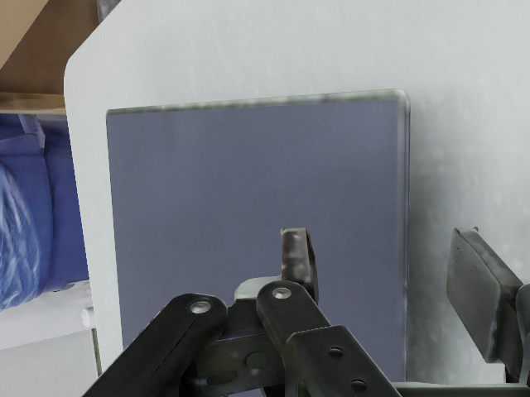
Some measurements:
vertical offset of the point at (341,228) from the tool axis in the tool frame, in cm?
down by 2.0 centimeters

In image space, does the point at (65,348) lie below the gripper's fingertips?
yes

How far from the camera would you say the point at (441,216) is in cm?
26.1 centimeters

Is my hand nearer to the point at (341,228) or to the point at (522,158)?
the point at (341,228)

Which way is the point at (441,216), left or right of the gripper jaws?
right

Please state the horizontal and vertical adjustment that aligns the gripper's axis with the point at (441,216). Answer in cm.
right by 4.8 centimeters, down by 2.0 centimeters

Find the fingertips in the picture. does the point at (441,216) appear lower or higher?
higher

